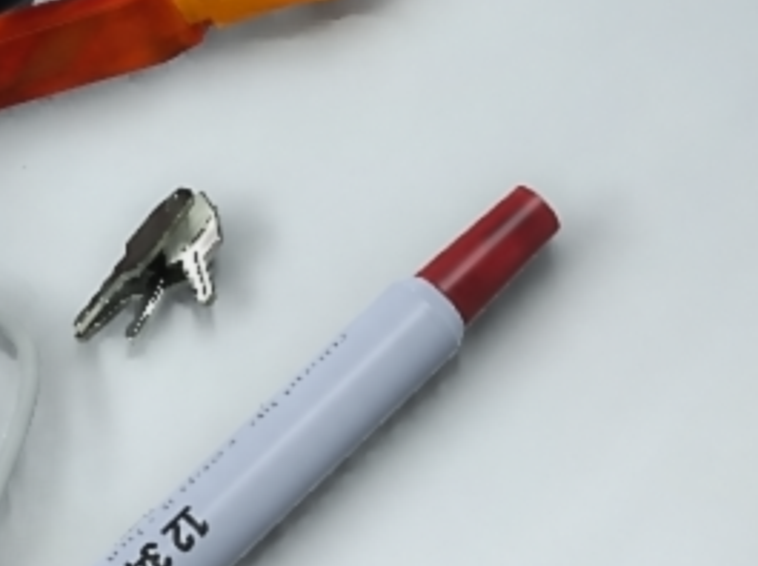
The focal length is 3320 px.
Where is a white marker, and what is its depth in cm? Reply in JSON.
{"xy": [367, 373], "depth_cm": 65.2}
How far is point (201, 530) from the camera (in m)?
0.644
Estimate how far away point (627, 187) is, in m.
0.677
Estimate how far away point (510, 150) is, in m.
0.708
